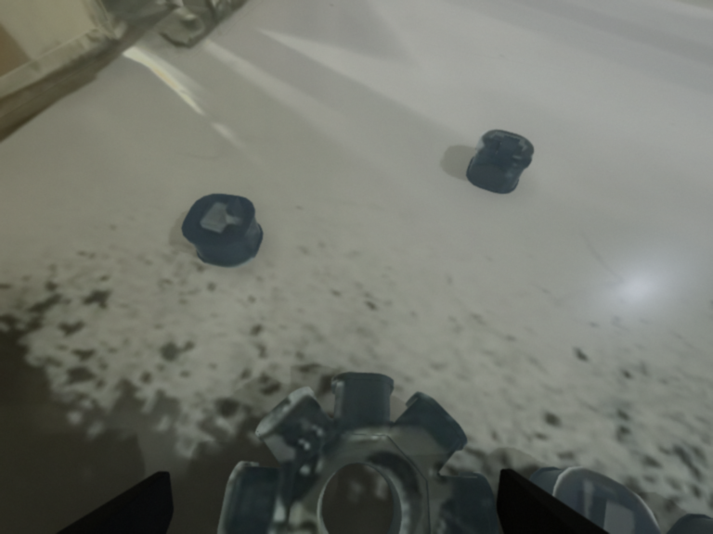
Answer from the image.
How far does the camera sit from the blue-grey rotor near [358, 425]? 0.107 metres
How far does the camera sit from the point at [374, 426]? 0.107 metres
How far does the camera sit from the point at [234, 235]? 0.153 metres
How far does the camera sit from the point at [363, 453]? 0.104 metres
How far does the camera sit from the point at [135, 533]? 0.075 metres
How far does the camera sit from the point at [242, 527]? 0.093 metres
